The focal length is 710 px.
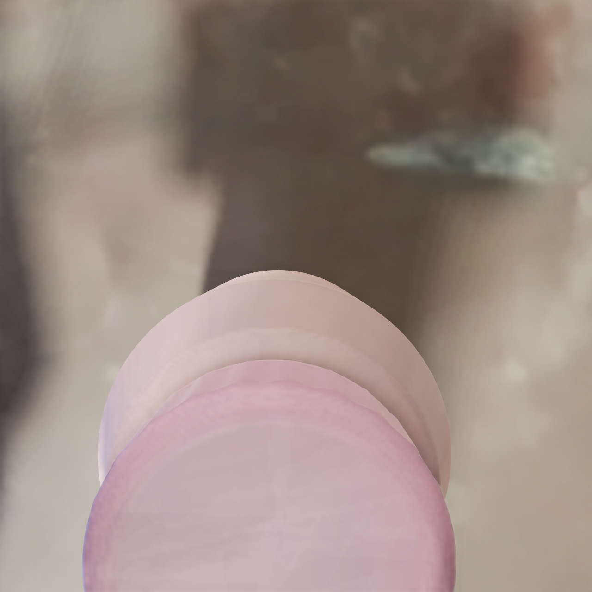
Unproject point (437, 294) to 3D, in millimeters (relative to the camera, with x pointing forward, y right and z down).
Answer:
(306, 61, -1)

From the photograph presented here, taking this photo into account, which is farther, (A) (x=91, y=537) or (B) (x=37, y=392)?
(B) (x=37, y=392)

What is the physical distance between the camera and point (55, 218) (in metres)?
0.302

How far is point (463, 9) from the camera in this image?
0.299 metres

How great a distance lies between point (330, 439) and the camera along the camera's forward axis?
0.098 m

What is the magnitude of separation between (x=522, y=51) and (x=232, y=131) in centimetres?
12.7

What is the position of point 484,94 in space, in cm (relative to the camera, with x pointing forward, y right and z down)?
(30.1, 7.9, -8.5)

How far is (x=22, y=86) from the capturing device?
298 mm

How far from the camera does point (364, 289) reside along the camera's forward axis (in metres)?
0.306

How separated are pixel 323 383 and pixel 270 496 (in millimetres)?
18

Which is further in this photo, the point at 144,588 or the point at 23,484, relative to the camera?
the point at 23,484

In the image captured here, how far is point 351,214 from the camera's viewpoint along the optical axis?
304 mm

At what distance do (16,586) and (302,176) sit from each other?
0.217 metres

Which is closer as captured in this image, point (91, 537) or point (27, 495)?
point (91, 537)

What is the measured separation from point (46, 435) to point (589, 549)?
242mm

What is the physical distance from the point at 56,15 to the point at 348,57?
0.402 ft

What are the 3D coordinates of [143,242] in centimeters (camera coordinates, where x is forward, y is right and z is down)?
(30.3, -6.5, -2.3)

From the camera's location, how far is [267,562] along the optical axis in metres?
0.099

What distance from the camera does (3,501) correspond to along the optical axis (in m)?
0.309

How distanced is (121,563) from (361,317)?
69 mm

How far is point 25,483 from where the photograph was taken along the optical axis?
1.012ft
